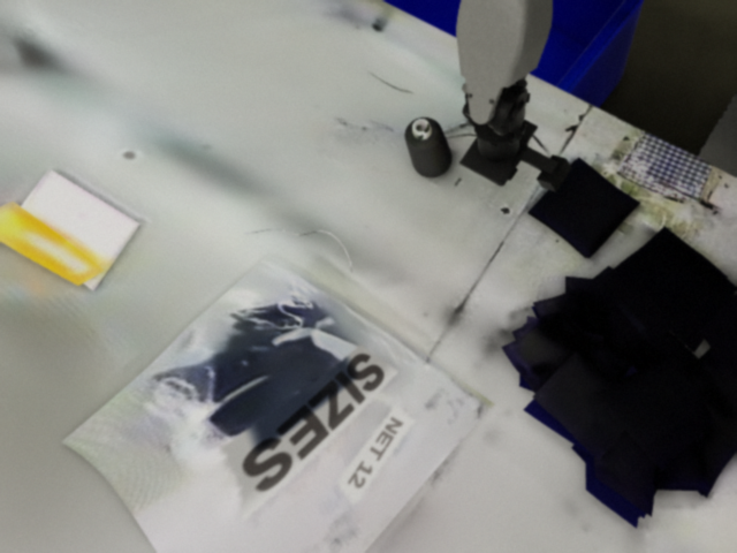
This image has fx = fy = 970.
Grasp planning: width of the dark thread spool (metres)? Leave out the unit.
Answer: 0.06
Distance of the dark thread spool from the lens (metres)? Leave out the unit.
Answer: 1.43
